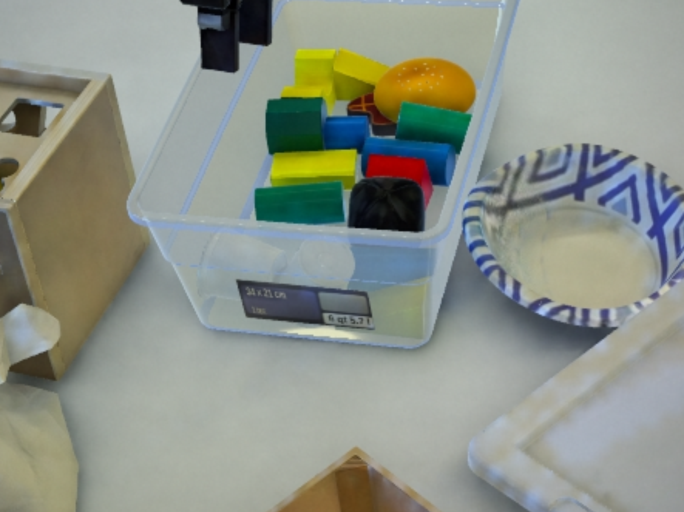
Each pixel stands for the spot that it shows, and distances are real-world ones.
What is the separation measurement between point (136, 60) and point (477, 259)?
0.417m

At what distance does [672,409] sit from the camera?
39.08 inches

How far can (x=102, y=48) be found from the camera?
1395mm

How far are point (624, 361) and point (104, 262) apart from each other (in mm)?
347

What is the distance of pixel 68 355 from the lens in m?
1.118

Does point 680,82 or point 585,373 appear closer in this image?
point 585,373

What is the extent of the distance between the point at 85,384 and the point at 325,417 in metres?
0.159

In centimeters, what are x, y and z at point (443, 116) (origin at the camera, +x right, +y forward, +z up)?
(7.0, 121.4, 9.7)

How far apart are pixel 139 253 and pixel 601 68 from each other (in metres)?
0.374

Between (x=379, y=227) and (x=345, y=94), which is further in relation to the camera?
(x=345, y=94)

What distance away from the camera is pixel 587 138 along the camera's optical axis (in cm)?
124.2

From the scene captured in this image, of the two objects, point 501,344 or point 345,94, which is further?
point 345,94

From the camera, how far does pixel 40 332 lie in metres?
1.038

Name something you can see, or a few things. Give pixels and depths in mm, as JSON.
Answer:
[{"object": "crumpled off-white sheet", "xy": [3, 478], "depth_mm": 1002}, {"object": "dark green block", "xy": [291, 127], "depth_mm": 1229}, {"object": "wooden shape sorter cube", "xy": [60, 208], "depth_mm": 1079}]

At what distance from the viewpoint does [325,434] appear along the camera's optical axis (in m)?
1.054

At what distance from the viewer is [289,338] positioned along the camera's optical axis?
44.10 inches

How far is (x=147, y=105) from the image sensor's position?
1.329 metres

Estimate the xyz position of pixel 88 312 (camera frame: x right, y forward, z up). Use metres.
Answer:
(-0.164, 1.135, -0.037)
